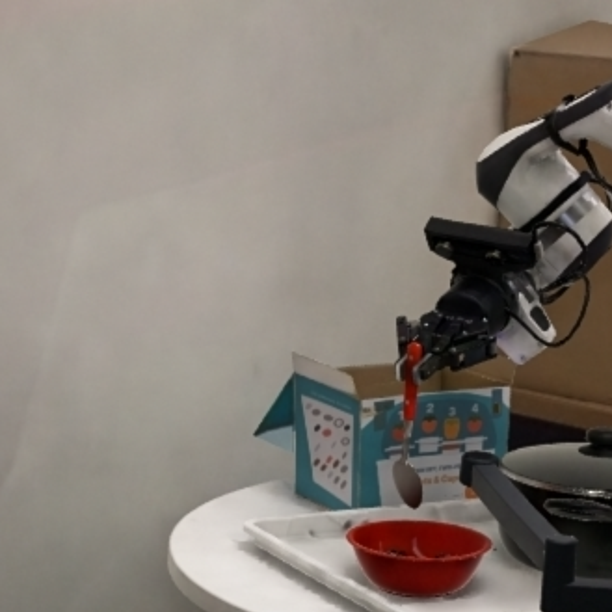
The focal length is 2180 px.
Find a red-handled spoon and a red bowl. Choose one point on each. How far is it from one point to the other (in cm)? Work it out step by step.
Red-handled spoon: pixel (406, 475), depth ≈ 240.7 cm
Red bowl: pixel (412, 540), depth ≈ 251.1 cm
Gap in the image plane ≈ 7.8 cm
Depth gap = 251.1 - 240.7 = 10.4 cm
Distance = √(gap in the image plane² + depth gap²) = √(7.8² + 10.4²) = 13.0 cm
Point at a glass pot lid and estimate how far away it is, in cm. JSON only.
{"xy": [549, 467], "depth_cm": 253.2}
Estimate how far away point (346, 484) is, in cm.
273.1
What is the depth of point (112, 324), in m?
2.874
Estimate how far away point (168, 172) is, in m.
2.913
